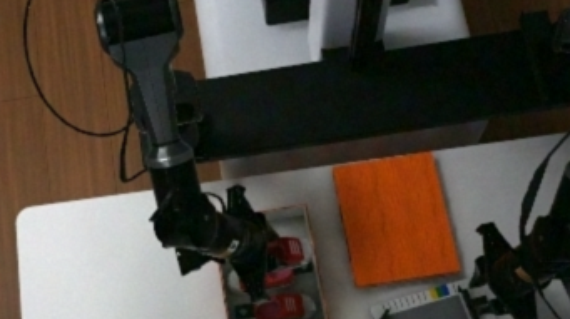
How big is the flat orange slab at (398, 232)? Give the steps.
True span ≈ 19.8 cm
Edges: (383, 158), (408, 282)
Apparent span = sqrt((408 - 383)^2 + (282 - 158)^2) = 126 px
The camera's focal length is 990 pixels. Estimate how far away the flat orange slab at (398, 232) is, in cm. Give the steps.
Distance = focal length * true span / apparent span = 990 * 19.8 / 126 = 155.6 cm
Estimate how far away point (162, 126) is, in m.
1.162
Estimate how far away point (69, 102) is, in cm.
249.9
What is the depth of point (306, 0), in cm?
173.4
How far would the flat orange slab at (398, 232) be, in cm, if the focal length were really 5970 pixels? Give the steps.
Distance = focal length * true span / apparent span = 5970 * 19.8 / 126 = 938.1 cm
